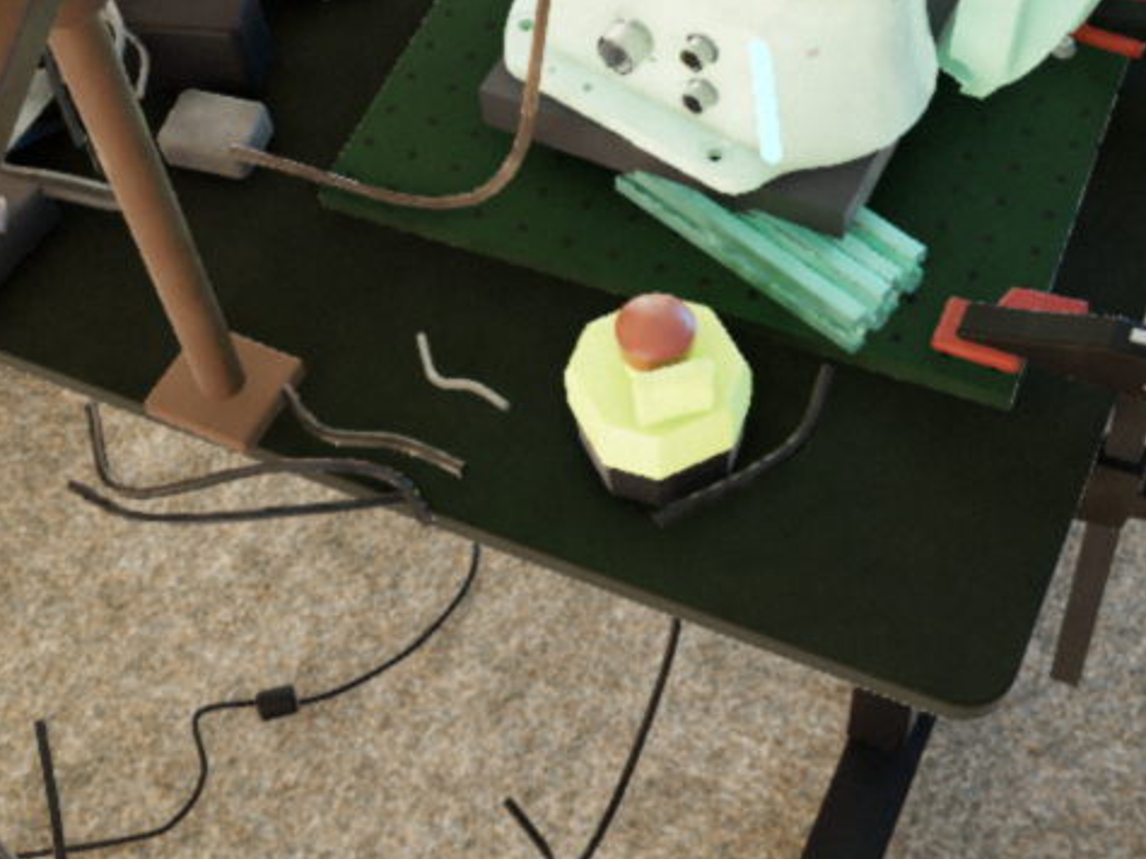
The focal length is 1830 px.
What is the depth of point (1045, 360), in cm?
89.2
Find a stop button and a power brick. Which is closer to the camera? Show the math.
Stop button: pixel (691, 392), depth ≈ 81.7 cm
Power brick: pixel (227, 124), depth ≈ 99.0 cm
Depths: 81.7 < 99.0
Closer: stop button
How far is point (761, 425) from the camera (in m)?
0.90
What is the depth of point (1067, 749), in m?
1.59
